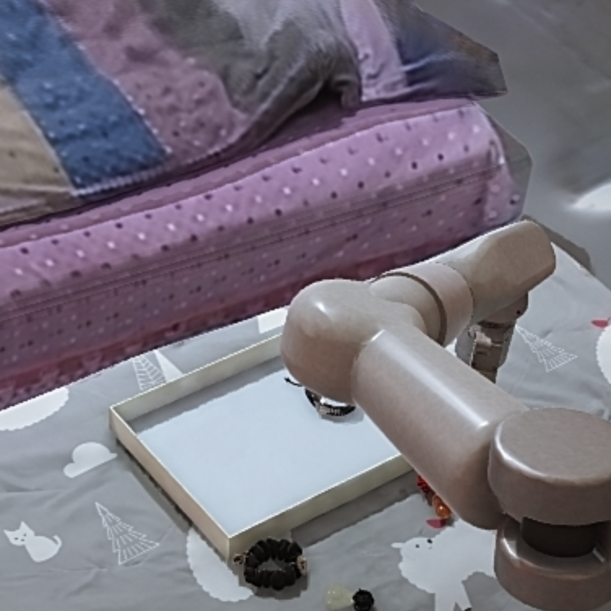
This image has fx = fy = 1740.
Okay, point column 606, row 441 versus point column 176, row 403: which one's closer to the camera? point column 606, row 441
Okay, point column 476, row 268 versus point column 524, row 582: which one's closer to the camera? point column 524, row 582
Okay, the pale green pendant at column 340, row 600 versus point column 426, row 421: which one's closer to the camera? point column 426, row 421
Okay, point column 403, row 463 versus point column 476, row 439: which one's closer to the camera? point column 476, row 439
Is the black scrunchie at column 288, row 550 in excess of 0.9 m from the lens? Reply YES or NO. YES.
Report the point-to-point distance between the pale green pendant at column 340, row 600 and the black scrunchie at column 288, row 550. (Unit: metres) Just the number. 0.08
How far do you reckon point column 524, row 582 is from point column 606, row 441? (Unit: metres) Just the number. 0.12
